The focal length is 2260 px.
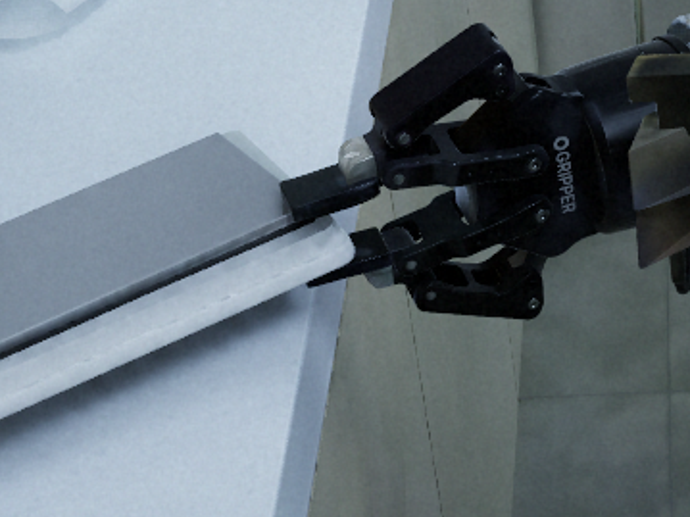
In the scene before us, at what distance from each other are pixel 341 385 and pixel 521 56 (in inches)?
46.78

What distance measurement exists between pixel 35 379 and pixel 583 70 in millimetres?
254

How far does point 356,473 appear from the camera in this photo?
1112 millimetres

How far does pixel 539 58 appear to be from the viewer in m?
2.44

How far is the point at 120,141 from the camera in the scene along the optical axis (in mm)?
1074

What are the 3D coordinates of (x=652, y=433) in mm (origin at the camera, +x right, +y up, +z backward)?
(293, -167, -2150)

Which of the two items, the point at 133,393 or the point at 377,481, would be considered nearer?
the point at 133,393

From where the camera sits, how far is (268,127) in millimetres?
1065

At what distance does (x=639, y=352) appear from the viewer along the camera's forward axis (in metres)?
2.25

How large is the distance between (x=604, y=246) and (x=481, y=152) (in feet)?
4.96

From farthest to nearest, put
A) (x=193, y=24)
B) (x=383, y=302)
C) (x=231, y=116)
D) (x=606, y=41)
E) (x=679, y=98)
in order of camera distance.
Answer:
(x=606, y=41), (x=383, y=302), (x=193, y=24), (x=231, y=116), (x=679, y=98)

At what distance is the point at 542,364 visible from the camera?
225.9 centimetres

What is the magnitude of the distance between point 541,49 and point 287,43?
133.2cm

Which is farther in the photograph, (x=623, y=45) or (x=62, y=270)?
(x=623, y=45)

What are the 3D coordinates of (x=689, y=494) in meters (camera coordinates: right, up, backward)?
(0.316, -0.217, -2.074)

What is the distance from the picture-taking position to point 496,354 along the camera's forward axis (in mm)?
1819

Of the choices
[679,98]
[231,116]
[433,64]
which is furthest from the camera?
[231,116]

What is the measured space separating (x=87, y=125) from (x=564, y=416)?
1170mm

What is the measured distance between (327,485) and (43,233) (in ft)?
0.63

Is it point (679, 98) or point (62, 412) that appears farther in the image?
point (62, 412)

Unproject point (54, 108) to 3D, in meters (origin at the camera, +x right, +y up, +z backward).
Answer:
(-0.142, 0.073, -1.108)

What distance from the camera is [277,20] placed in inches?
45.18

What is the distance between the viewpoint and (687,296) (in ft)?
7.59
